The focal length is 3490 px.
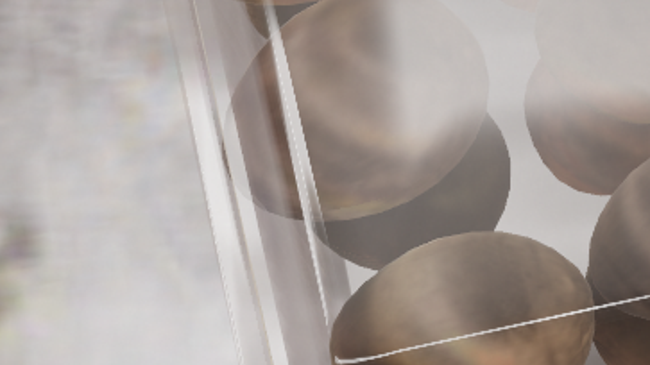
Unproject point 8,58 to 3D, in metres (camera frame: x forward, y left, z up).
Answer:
(0.677, 0.062, 0.024)

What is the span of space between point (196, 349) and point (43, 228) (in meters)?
0.040

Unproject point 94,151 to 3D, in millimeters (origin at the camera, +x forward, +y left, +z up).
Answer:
(664, 44, 6)

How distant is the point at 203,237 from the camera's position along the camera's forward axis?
0.652 meters

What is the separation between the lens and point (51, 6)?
683 mm

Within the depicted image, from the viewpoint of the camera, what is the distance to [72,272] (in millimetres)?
651

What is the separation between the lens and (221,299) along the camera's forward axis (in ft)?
2.116

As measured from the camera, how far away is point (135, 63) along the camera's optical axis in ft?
2.211

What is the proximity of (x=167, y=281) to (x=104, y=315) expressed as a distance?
1.3 cm

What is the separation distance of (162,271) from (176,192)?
0.017 meters

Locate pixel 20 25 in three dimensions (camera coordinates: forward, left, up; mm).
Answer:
(681, 59, 31)

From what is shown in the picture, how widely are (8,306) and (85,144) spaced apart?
0.037 m

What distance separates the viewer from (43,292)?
65.0 cm

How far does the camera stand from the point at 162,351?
2.102 feet

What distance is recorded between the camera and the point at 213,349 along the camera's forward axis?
0.640 m

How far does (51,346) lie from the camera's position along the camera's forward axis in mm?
644

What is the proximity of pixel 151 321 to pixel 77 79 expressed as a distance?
0.056m
